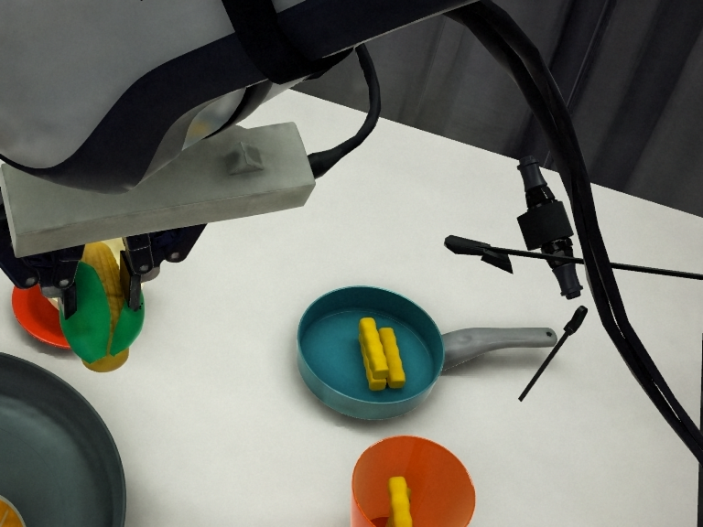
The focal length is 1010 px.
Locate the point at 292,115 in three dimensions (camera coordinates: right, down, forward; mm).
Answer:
(-58, -145, 986)

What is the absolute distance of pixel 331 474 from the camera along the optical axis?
0.71m

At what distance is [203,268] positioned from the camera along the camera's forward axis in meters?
0.83

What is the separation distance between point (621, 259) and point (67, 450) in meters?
0.52

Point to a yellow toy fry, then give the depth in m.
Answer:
[365,325], 0.780 m

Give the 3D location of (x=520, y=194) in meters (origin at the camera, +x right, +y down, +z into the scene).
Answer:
(0.161, -0.066, 0.962)

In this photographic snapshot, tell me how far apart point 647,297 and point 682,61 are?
2.281 feet

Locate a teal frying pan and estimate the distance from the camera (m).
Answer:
[341,391], 0.764 m

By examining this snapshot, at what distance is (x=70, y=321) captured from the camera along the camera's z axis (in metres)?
0.59

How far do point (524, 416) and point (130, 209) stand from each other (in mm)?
444

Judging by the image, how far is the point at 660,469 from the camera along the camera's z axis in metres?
0.77

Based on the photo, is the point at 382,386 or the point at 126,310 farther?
the point at 382,386

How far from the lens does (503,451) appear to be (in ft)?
2.47

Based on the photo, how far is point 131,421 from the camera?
2.353 feet

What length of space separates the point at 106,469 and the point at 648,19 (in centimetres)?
104.6

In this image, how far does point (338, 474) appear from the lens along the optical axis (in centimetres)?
71.6

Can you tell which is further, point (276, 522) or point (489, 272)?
point (489, 272)

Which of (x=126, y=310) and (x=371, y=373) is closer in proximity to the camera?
(x=126, y=310)

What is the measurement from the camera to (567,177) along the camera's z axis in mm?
350
